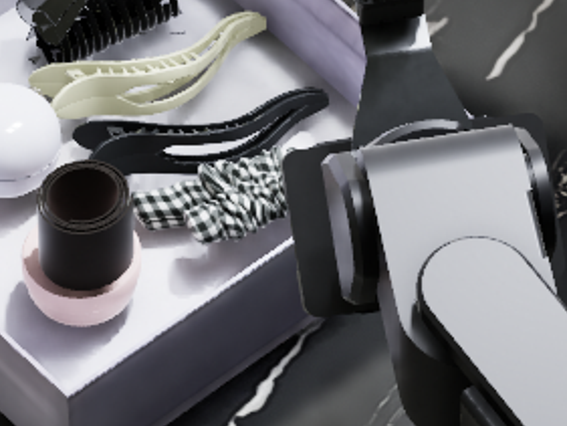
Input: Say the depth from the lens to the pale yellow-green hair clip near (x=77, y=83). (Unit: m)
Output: 2.1
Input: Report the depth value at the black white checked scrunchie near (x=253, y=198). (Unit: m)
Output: 2.1
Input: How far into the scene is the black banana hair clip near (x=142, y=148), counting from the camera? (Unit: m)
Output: 2.1
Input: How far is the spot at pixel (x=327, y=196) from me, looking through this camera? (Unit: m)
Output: 1.8
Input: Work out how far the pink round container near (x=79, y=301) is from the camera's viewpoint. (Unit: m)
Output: 2.1
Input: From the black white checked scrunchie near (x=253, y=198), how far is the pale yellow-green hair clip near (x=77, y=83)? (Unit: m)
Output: 0.1
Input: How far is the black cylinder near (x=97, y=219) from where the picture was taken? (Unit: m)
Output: 2.0
